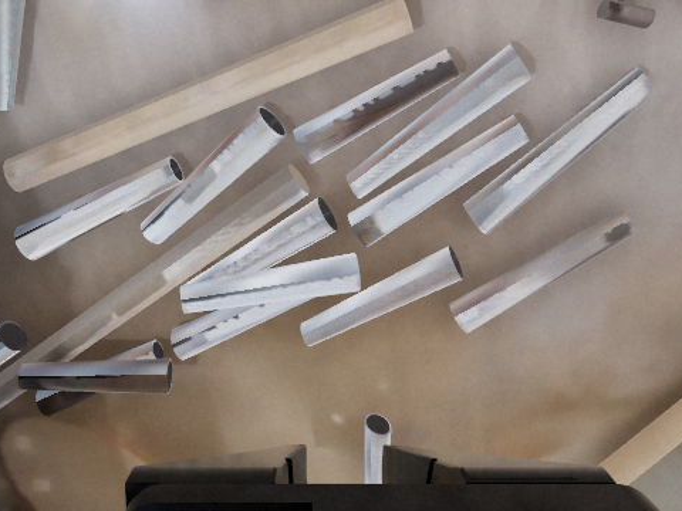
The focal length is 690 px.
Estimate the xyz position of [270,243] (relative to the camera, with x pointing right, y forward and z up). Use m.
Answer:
(-0.015, 0.150, 0.003)

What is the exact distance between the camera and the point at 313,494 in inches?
3.49

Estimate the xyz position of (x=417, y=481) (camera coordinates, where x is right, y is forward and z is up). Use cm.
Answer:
(1.3, 12.3, -4.0)

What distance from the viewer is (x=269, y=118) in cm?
14.4

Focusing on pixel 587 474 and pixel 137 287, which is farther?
pixel 137 287

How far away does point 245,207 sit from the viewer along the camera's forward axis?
5.75 inches

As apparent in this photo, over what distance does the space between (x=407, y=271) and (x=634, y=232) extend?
0.158ft

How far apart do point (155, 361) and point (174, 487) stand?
7.6 cm

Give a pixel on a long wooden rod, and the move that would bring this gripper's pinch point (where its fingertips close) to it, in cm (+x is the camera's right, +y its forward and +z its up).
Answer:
(118, 136), offset (-4.6, -3.2, 7.7)

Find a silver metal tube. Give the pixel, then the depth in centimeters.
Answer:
(472, 156), 14.1 centimeters

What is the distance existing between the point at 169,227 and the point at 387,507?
0.086 meters

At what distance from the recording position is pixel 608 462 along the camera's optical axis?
0.182m

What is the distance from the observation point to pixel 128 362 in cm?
16.2

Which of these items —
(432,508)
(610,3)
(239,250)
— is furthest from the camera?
(239,250)

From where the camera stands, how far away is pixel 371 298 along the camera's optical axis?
6.20 inches

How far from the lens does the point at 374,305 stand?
157 millimetres

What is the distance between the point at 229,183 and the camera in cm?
14.5

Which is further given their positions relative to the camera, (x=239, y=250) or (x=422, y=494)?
(x=239, y=250)

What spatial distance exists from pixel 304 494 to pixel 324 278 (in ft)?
0.211
